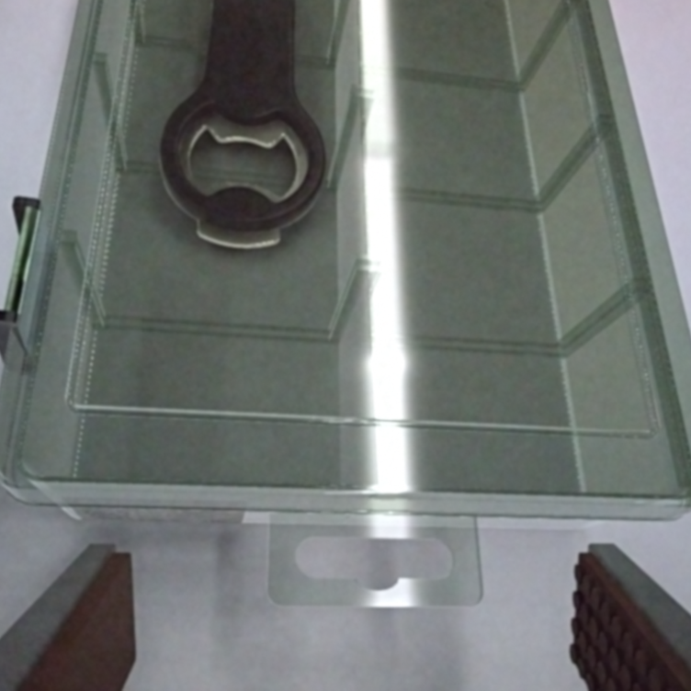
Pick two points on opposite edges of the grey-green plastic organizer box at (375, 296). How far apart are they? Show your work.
Actual size ≈ 13.4 cm
Edges: (6, 296), (681, 296)
Size in the image = 681 − 6 = 675 px
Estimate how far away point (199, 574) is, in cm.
15.5
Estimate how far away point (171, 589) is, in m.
0.153
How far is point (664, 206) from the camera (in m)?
0.224
